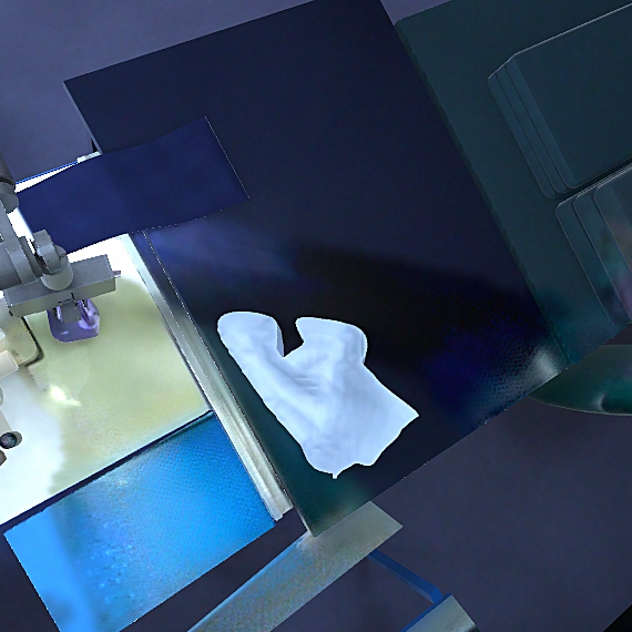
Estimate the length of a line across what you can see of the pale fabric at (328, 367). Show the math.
Actual size ≈ 25.4 cm
Endpoints: (269, 409), (366, 341)
Size in pixels = sqrt((366 - 269)^2 + (409 - 341)^2) = 118 px
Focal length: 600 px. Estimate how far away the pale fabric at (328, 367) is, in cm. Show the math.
Depth = focal length * actual size / size in pixels = 600 * 25.4 / 118 = 129.2 cm
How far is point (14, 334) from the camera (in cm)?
113.5
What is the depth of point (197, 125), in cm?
130.2
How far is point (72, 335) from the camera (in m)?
1.127
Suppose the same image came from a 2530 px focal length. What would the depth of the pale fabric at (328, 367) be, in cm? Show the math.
Depth = focal length * actual size / size in pixels = 2530 * 25.4 / 118 = 544.6 cm
